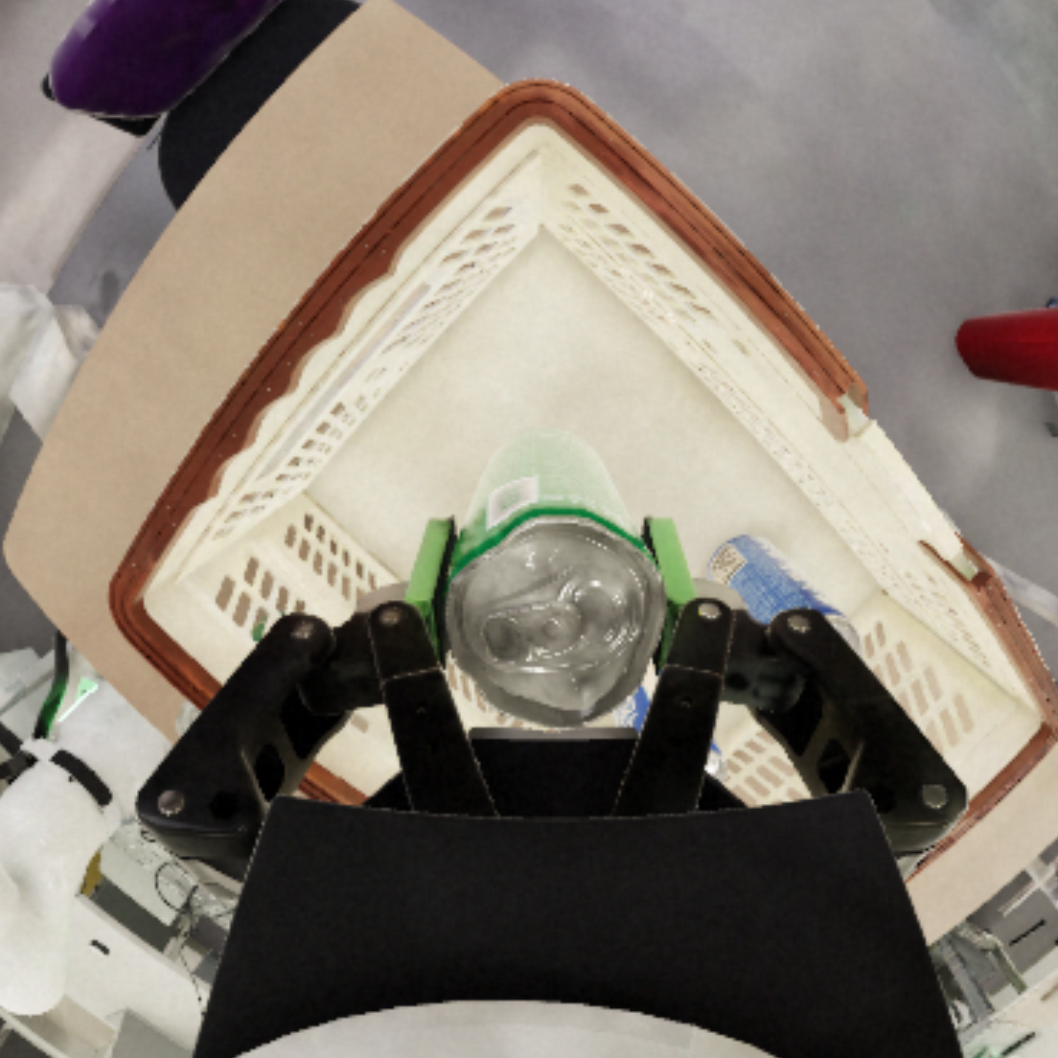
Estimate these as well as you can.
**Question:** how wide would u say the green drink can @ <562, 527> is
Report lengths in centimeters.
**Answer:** about 5.1 cm

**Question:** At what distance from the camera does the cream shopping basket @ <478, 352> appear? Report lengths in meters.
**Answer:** about 0.367 m

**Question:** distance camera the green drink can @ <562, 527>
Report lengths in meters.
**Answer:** about 0.127 m

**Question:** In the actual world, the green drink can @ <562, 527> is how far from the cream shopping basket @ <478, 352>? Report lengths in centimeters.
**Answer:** about 25.6 cm

